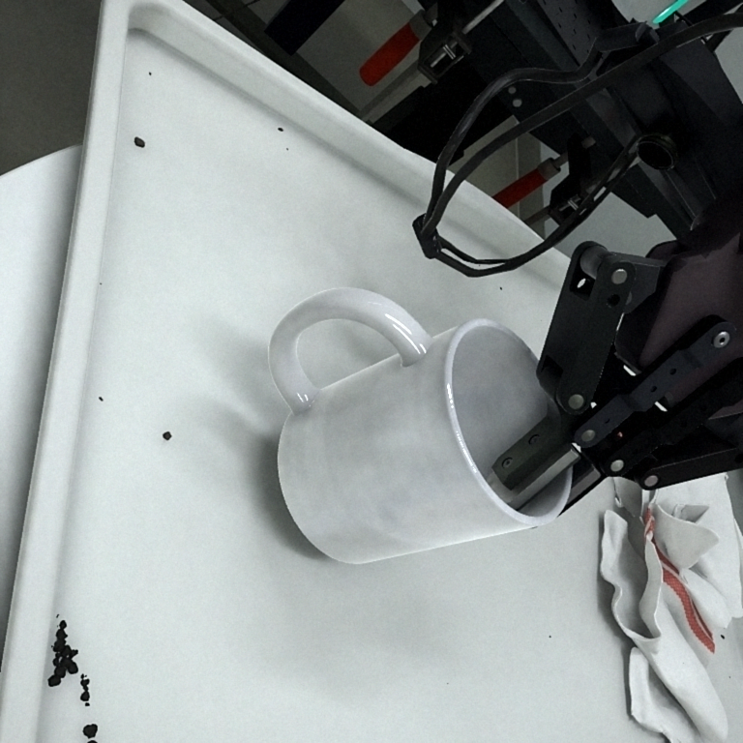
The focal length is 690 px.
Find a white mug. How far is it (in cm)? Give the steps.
Pixel: (362, 460)
Edges: (388, 298), (441, 546)
Apparent size = sqrt((441 - 388)^2 + (546 - 298)^2) = 254 px
Real size: about 9.7 cm
Depth = focal length * real size / apparent size = 690 * 9.7 / 254 = 26.4 cm
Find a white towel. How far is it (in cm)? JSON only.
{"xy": [673, 591], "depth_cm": 53.6}
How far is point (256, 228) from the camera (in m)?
0.375
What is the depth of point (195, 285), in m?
0.332
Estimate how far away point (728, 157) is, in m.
0.296
